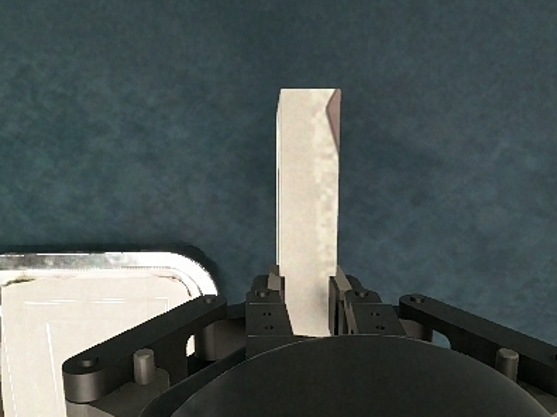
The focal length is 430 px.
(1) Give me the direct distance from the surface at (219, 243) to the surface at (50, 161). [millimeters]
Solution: About 130mm.
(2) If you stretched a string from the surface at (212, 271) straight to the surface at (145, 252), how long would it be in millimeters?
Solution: Just about 50mm.
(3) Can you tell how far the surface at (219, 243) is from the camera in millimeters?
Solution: Around 312mm.
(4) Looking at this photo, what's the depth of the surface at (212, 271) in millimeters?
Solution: Estimated at 315mm.
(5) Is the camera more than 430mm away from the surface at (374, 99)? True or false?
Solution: false
